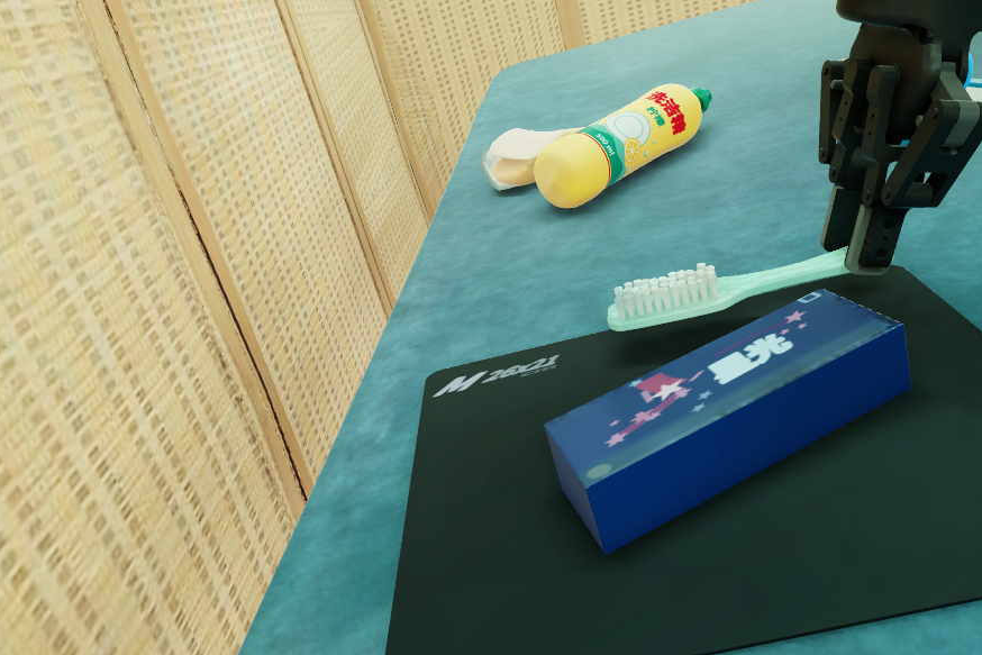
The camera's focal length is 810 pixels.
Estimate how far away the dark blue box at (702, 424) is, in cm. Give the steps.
Actual size ~ 17.2 cm
Opposite edges: (565, 494), (904, 324)
Size in the image = sqrt((904 - 565)**2 + (494 - 324)**2) = 379 px
Depth = focal length * actual size / size in the image = 810 * 17.2 / 379 = 36.8 cm
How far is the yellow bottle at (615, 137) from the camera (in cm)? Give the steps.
Actual size ~ 5.6 cm
Opposite edges: (604, 116), (633, 171)
Size in the image = sqrt((633 - 604)**2 + (171 - 116)**2) = 62 px
Depth = focal length * actual size / size in the image = 810 * 5.6 / 62 = 73.2 cm
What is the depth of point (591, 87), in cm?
112.2
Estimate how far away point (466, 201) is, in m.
0.813
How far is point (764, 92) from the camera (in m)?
0.878
